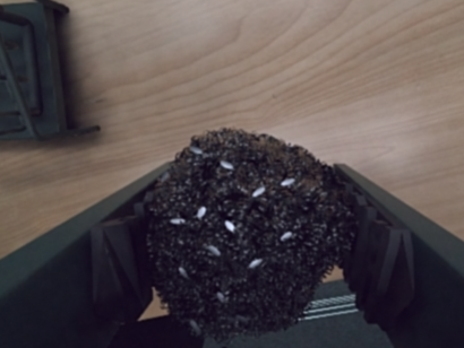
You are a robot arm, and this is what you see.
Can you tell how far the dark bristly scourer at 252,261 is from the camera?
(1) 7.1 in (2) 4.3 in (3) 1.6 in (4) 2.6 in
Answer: 3
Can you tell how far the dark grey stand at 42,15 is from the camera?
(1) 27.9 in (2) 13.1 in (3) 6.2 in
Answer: 3
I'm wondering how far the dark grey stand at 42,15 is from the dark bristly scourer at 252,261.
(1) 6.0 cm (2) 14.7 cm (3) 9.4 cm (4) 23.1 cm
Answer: 4
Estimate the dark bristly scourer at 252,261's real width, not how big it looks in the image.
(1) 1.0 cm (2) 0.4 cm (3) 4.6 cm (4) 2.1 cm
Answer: 3
